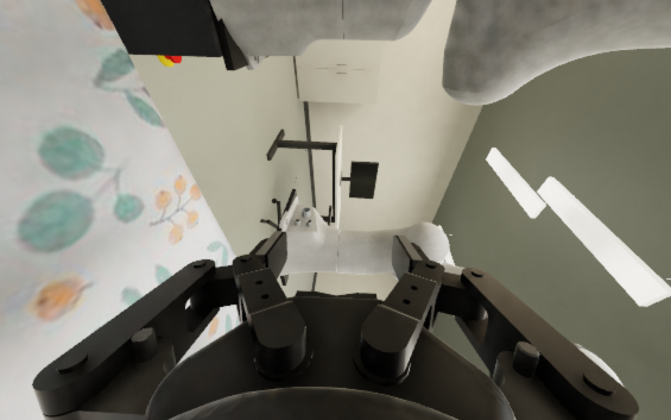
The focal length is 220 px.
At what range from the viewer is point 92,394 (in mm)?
57

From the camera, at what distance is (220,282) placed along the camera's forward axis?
10.2 cm

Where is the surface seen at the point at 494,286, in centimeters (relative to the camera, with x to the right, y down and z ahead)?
(6.5, 3.0, 9.1)

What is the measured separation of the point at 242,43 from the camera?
10.97 inches

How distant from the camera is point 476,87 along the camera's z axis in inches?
10.83

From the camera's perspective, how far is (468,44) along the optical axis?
0.256 metres

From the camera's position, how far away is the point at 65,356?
60mm

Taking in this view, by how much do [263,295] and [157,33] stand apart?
33.9cm

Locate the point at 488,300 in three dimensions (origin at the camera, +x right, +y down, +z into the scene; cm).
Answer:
(5.6, 3.3, 8.2)

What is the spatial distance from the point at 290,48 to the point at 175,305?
12.75 inches

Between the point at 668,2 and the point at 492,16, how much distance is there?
12.5 centimetres

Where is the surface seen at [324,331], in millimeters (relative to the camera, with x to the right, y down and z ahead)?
(-3, 36, 69)

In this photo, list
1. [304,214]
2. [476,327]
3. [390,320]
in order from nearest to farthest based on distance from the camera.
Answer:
[390,320], [476,327], [304,214]

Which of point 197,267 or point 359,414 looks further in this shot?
point 197,267

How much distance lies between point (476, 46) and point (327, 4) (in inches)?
7.03

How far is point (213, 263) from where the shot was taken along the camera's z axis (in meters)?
0.105

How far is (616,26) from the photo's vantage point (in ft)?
0.633

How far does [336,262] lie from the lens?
1.771 feet

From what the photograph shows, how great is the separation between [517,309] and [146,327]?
0.119 meters

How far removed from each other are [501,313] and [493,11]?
0.314 metres

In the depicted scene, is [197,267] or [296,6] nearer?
[197,267]

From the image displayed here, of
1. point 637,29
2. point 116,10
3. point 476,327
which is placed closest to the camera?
point 476,327

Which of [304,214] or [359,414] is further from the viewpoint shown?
[304,214]
